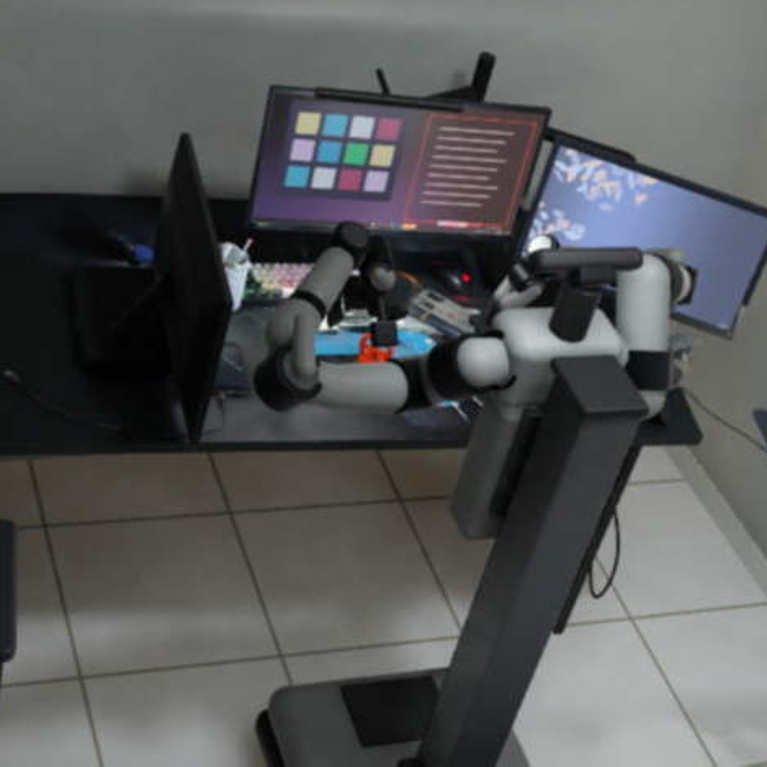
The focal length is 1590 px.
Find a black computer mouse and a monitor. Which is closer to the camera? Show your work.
Black computer mouse: pixel (461, 288), depth ≈ 330.5 cm
Monitor: pixel (192, 342), depth ≈ 266.3 cm
Compare the depths: 266.3 < 330.5
Closer to the camera: monitor
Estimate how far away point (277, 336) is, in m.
2.36
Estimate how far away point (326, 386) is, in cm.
235.4
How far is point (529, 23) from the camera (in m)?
3.43
